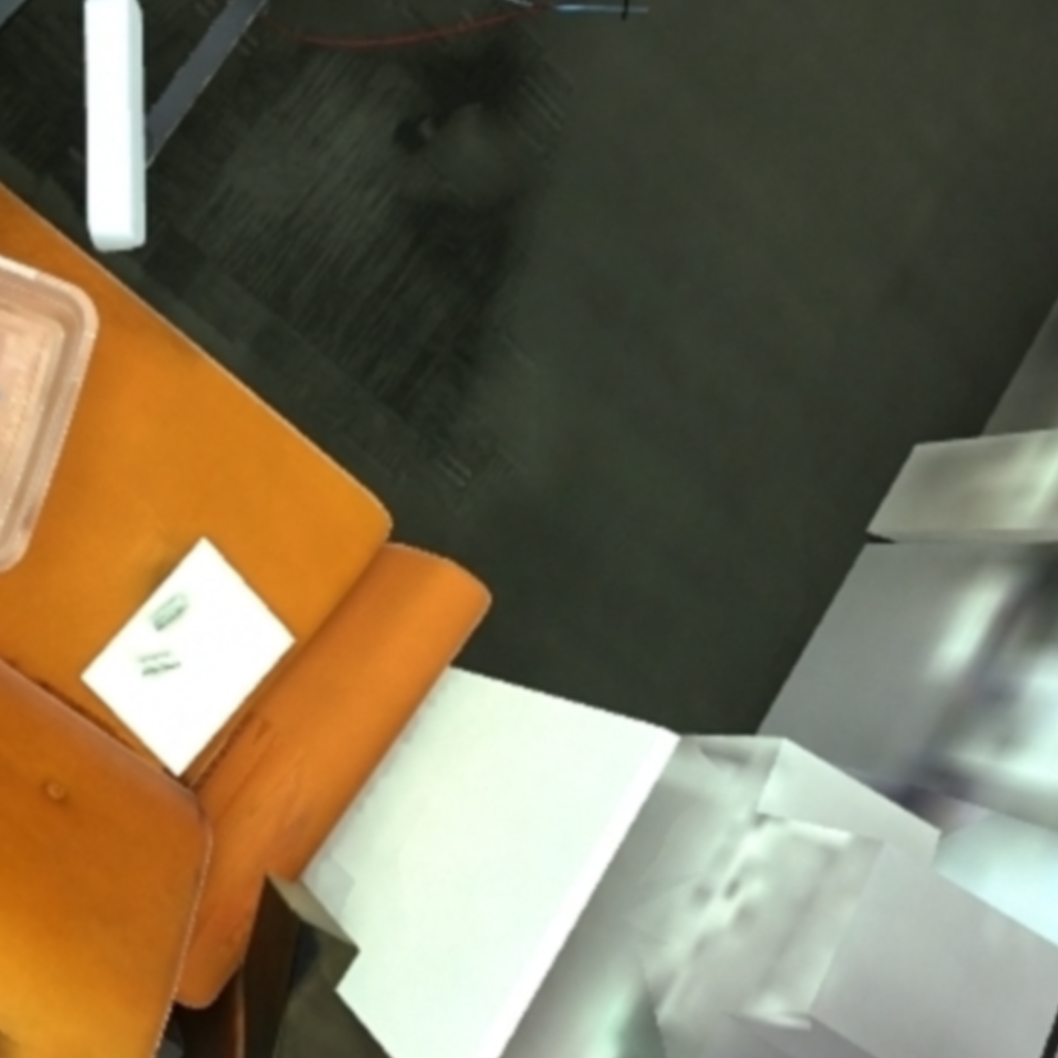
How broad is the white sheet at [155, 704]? I'd estimate 0.28 m.
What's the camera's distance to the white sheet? Depth: 1.53 m.
